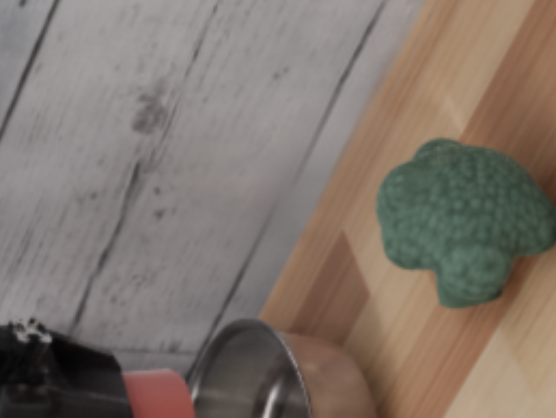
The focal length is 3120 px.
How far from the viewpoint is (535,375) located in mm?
908

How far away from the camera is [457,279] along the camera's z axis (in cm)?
88.3

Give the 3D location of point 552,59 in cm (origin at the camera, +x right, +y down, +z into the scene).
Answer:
(8.0, -4.3, 91.1)

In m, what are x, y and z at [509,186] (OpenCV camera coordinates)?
(0.066, -0.006, 0.892)

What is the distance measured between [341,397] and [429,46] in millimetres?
113

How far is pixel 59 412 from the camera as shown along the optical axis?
0.953 metres

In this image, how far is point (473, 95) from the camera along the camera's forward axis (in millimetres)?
950

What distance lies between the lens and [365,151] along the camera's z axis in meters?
1.008

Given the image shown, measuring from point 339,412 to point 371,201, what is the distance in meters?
0.072

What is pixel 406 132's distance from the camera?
0.985 metres

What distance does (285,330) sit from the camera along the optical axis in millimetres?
1050

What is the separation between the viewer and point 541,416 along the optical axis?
0.903 metres
